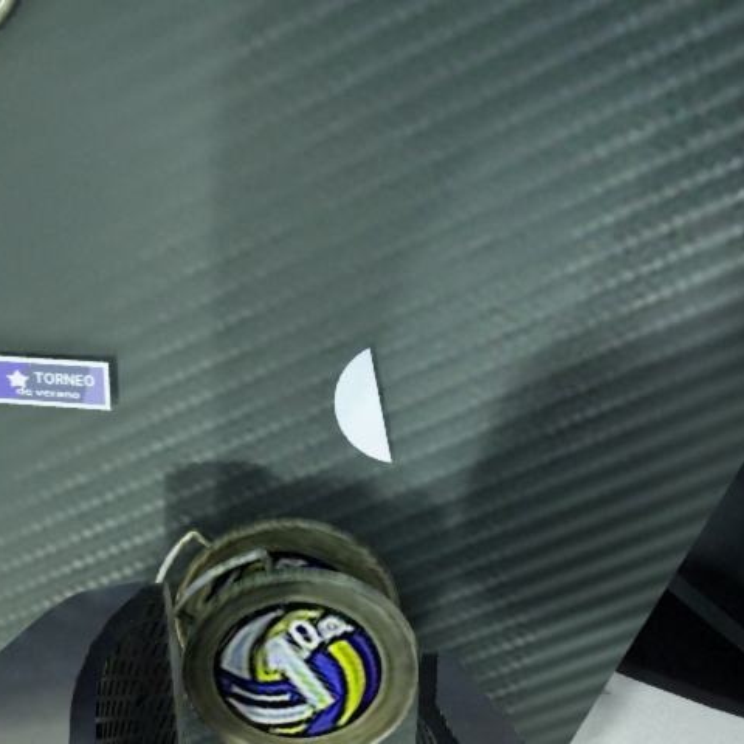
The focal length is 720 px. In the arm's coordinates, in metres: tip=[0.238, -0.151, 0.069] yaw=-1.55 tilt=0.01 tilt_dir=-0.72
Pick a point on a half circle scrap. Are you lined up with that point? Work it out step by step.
Half circle scrap: pixel (352, 385)
Going straight down, the gripper lands at: (303, 637)
Error right in the image ≈ 0.009 m
Error up in the image ≈ 0.048 m
Image right, in the arm's axes = (cos(yaw), sin(yaw)) = (cos(-1.55), sin(-1.55)) = (0.021, -1.000)
Image up, in the arm's axes = (-sin(yaw), cos(yaw)) = (1.000, 0.021)
Move = error right * image right + error up * image up = 0.009 * (0.021, -1.000) + 0.048 * (1.000, 0.021) = (0.048, -0.008) m
New position = tip + move = (0.238, -0.151) + (0.048, -0.008) = (0.286, -0.159) m
Length of the move = sqrt(0.048^2 + (-0.008)^2) = 0.049 m
Lined up (within 0.02 m)? 0.049 >= 0.02, so no
